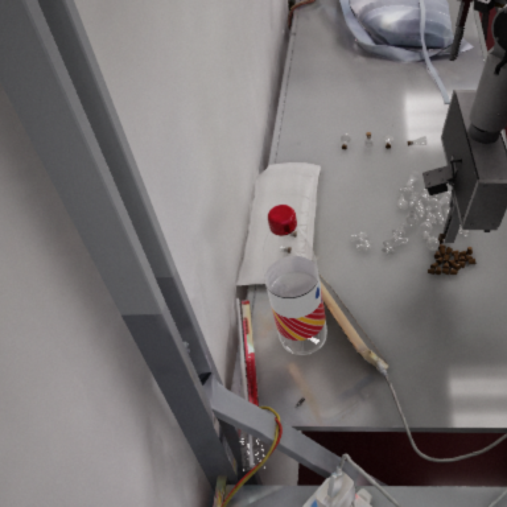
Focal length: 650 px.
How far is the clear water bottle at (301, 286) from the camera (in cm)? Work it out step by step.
Actual size ≈ 6.3 cm
Endpoints: (268, 294), (320, 283)
Apparent size = sqrt((320 - 268)^2 + (294 - 283)^2) = 53 px
Distance = focal length * actual size / apparent size = 650 * 6.3 / 53 = 77.3 cm
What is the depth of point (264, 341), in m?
0.863
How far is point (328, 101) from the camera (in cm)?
122.5
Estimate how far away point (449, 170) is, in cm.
79.5
